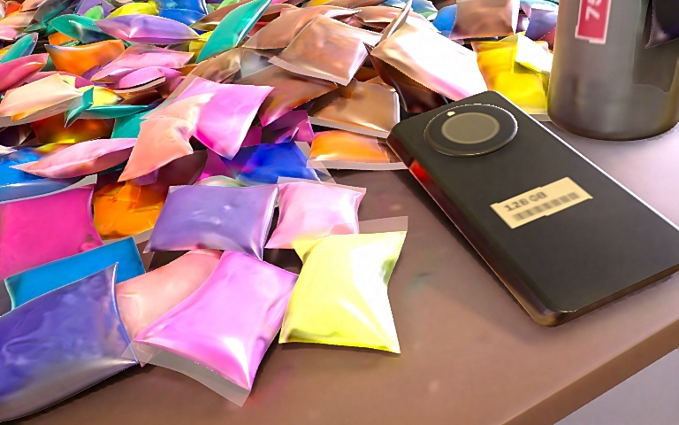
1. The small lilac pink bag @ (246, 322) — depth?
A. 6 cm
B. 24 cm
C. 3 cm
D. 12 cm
B
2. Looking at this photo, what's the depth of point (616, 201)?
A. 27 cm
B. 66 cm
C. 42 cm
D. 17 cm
A
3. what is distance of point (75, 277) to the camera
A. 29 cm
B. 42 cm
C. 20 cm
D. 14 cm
A
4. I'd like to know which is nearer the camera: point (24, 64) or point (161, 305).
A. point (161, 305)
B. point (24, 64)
A
